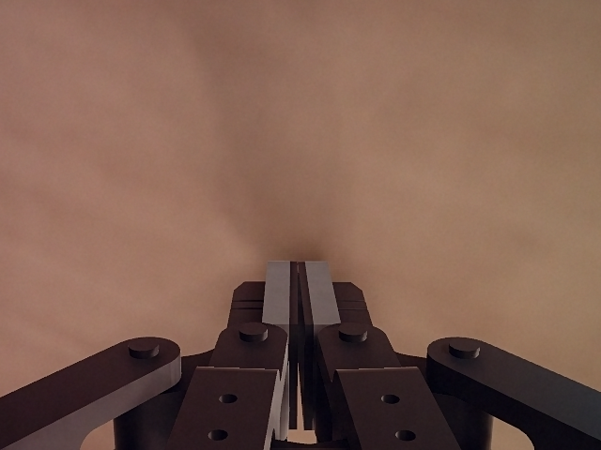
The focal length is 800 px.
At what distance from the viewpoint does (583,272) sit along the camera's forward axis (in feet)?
0.540

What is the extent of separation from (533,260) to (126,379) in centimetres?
8.8

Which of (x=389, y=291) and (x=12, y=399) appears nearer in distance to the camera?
(x=12, y=399)

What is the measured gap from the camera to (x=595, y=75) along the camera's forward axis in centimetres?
15.0

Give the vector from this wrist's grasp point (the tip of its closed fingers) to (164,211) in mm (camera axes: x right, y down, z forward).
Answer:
(-32, -23, 15)

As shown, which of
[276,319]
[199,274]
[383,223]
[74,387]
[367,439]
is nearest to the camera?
[367,439]

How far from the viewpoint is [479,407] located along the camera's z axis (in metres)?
0.126

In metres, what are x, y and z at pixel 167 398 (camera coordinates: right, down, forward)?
(-0.022, 0.028, 0.130)

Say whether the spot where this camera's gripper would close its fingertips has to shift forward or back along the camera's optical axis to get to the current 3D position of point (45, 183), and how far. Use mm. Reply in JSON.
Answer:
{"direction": "forward", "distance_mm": 24}

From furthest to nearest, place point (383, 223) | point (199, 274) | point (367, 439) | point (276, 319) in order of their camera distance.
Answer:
point (199, 274), point (383, 223), point (276, 319), point (367, 439)

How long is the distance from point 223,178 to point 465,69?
2.36 inches

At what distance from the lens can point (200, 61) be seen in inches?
6.90

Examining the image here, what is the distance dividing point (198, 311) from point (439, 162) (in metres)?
0.073

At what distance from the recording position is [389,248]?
0.177 metres

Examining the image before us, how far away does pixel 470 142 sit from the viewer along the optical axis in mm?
162

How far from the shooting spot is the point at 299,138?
17.4 cm

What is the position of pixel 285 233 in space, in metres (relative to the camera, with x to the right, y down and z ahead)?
(-0.004, 0.002, 0.184)

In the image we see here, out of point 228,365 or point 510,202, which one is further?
point 510,202

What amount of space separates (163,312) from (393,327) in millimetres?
60

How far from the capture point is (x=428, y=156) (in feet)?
0.545

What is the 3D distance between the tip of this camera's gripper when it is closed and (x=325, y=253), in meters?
0.015

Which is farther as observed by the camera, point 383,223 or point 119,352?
point 383,223

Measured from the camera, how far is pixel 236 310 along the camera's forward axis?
162 mm

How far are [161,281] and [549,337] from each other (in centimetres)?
9.3

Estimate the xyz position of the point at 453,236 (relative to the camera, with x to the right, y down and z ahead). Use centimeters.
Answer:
(3.2, 0.2, 17.1)

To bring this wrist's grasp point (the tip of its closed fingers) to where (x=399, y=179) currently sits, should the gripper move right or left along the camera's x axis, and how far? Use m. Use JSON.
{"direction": "right", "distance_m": 0.022}

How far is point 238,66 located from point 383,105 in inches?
1.29
